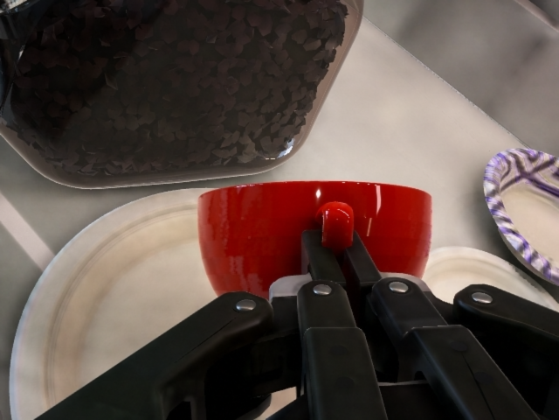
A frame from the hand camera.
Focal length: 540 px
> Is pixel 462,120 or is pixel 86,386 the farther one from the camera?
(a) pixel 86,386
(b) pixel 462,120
(b) pixel 462,120
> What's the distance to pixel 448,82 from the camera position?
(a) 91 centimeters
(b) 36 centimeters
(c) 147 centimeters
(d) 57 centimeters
(d) 57 centimeters
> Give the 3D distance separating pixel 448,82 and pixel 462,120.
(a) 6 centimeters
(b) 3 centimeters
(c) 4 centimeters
(a) 6 centimeters
